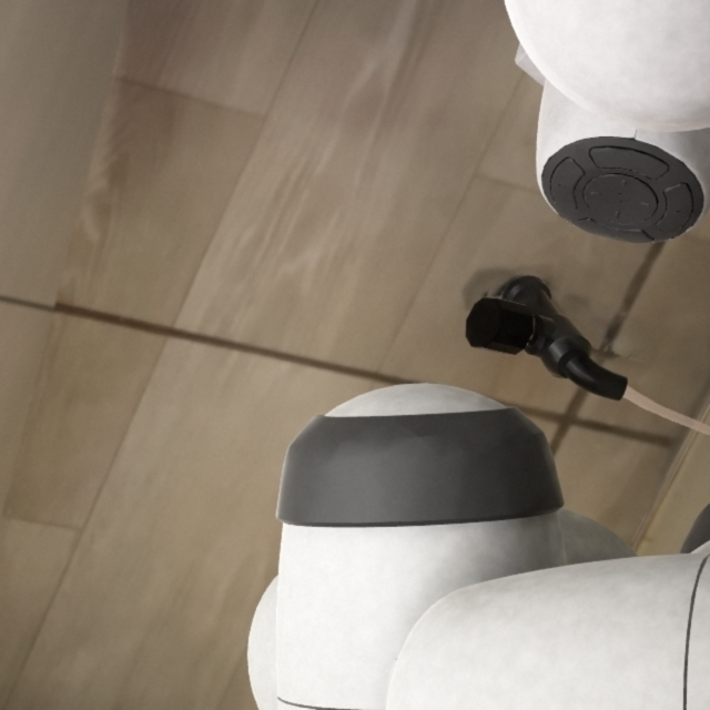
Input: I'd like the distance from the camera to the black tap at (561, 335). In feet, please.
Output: 4.8 feet
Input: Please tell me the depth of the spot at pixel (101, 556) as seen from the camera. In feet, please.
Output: 5.0 feet
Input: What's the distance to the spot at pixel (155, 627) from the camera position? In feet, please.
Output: 5.1 feet
